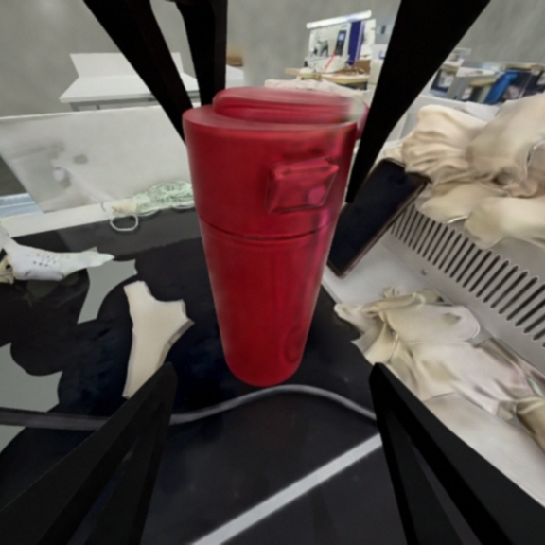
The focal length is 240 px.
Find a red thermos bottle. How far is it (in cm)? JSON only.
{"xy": [258, 252], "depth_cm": 9.3}
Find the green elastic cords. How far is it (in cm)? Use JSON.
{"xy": [167, 198], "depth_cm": 47.2}
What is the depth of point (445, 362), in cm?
21.9
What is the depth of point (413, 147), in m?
0.263
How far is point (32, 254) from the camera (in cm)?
29.4
